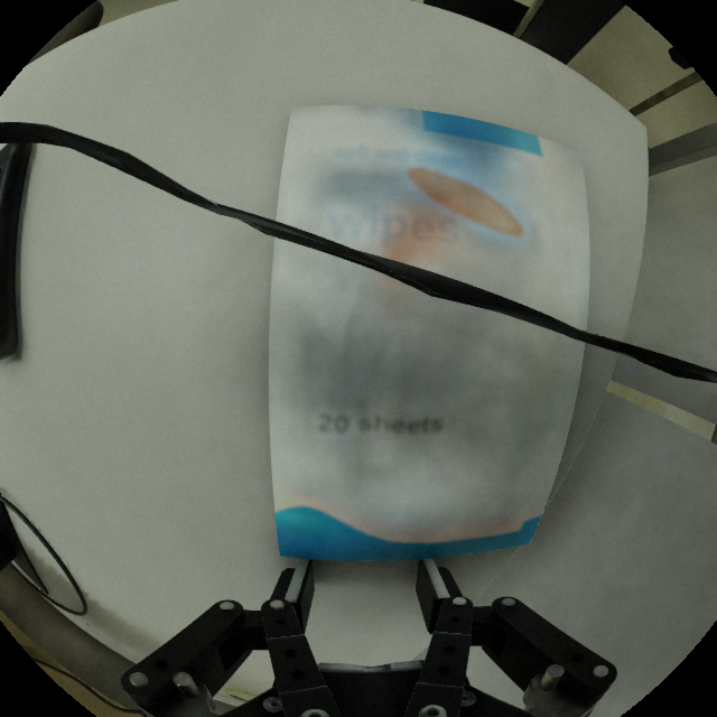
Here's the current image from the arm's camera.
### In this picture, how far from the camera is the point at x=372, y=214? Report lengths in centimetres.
Around 9.1 cm.

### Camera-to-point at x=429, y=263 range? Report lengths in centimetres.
Around 9.4 cm.

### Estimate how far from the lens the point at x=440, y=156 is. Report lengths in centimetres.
Around 8.7 cm.

